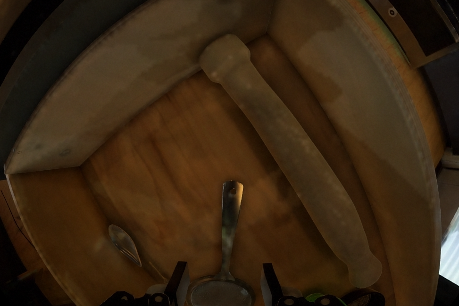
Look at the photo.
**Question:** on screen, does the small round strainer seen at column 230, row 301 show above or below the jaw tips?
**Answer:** below

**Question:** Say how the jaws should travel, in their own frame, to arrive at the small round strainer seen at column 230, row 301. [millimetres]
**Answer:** 3 mm right, 66 mm down and 26 mm forward

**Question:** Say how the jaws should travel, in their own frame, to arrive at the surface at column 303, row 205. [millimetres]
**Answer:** 71 mm right, 36 mm up and 43 mm forward

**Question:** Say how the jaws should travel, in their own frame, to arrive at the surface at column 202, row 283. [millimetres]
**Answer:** 25 mm left, 49 mm down and 37 mm forward

